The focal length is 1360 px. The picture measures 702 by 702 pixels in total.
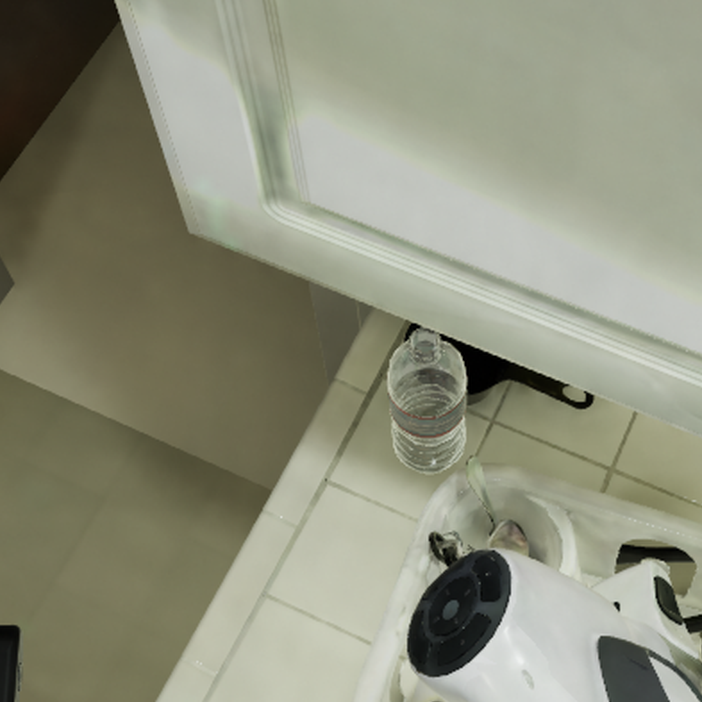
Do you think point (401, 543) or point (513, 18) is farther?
point (401, 543)

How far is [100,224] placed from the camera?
95.49 inches

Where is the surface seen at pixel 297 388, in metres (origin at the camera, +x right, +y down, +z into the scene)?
(-0.088, 0.061, 2.245)

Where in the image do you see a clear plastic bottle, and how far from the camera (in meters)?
(417,433), 1.084 meters

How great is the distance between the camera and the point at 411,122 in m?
0.56

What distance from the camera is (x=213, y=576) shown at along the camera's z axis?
2103 millimetres

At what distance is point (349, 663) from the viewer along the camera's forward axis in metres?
1.10

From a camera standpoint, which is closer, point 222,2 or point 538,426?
point 222,2

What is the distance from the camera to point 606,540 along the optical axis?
41.25 inches

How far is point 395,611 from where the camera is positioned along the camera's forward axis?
3.265 ft

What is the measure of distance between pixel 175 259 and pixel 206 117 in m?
1.77

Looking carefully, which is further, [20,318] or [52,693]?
[20,318]

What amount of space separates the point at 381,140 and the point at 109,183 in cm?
195.4

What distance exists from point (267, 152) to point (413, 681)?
0.56 meters

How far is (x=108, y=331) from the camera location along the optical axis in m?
2.32

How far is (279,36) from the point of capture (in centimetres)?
54.9

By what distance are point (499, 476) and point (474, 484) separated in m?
0.08

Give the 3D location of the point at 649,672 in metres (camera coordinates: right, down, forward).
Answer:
(0.135, 0.145, 0.618)
